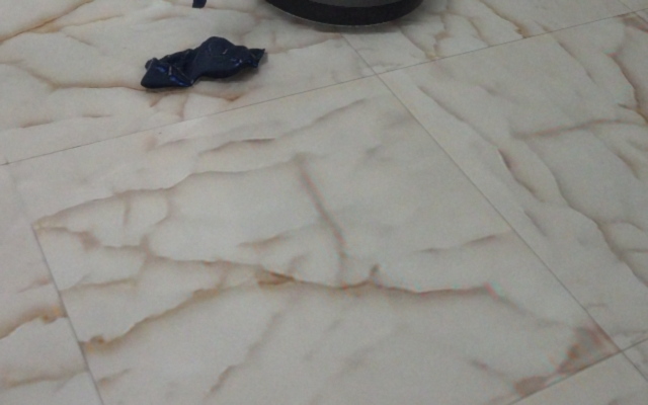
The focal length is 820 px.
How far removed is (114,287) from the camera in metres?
1.008

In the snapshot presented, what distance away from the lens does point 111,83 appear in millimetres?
1277

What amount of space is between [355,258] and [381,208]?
0.105 meters

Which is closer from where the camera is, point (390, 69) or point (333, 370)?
point (333, 370)

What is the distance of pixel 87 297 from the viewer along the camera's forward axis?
0.993 metres

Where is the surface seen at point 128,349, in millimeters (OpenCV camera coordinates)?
(-226, 170, 948)

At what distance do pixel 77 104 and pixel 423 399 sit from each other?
674 mm

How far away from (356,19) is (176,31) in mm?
309

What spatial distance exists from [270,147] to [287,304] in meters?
0.289

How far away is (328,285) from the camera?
3.447ft

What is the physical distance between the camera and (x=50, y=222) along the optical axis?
1067mm

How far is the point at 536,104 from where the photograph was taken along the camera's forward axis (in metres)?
1.371

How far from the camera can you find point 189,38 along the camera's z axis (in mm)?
1382

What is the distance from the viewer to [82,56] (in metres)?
1.315

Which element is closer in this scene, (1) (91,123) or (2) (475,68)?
(1) (91,123)

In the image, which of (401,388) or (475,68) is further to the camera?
(475,68)

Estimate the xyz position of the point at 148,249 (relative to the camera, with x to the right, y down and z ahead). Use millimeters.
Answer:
(-225, 60, 1055)
